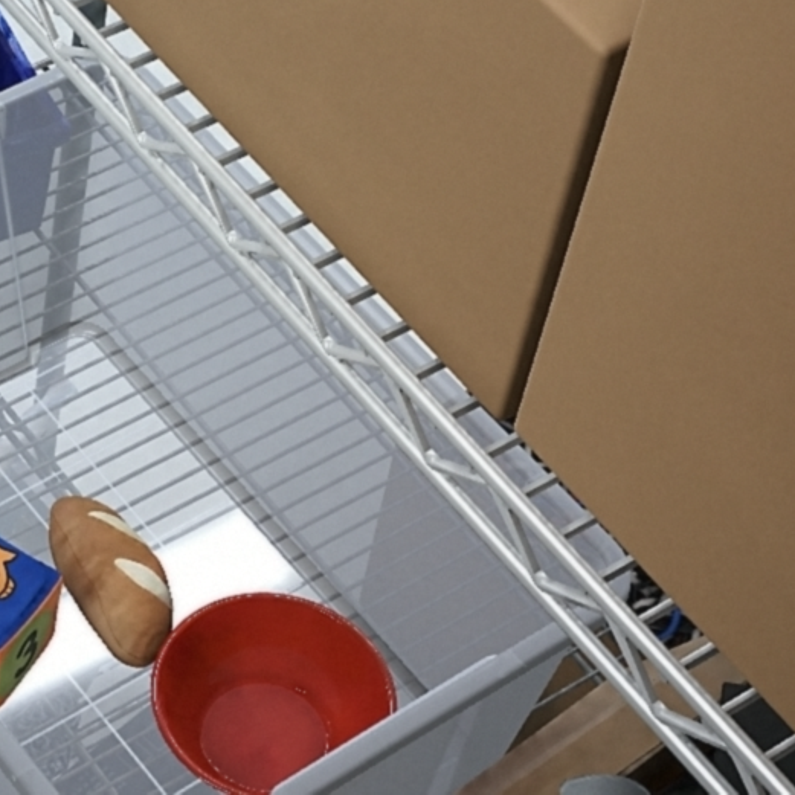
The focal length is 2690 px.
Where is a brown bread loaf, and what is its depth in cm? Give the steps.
Position in the image: (138, 629)
Edges: (74, 601), (150, 551)
Size in pixels = √((150 - 74)² + (601 - 551)²) = 91 px
Physical size ≈ 6.2 cm
Depth = focal length · physical size / size in pixels = 2690 · 6.2 / 91 = 183.3 cm
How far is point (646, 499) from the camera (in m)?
0.868
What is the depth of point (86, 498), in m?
1.857
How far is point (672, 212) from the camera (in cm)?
79.8
